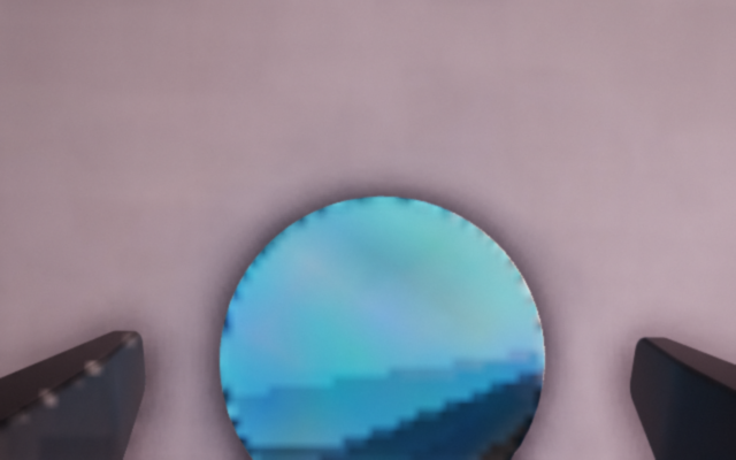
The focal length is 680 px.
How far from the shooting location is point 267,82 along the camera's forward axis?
12.3cm

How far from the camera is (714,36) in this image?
0.13m

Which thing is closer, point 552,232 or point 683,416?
point 683,416

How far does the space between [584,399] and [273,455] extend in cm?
5.6

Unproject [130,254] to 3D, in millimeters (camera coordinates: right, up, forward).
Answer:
(-42, -4, 121)

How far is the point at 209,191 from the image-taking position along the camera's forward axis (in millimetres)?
122

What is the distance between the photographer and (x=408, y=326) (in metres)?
0.11

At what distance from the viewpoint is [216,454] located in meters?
0.12

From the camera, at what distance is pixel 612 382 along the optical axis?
123 mm

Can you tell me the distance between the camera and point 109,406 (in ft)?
0.31

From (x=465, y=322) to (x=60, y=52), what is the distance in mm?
86

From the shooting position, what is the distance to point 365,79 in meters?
0.12

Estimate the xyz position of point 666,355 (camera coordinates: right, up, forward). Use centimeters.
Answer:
(4.3, -1.8, 9.8)

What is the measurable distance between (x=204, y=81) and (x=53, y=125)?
0.03m

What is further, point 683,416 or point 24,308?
point 24,308

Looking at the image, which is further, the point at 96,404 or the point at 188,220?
the point at 188,220

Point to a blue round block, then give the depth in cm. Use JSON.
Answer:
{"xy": [313, 378], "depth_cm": 10.7}

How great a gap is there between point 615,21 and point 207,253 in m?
0.09
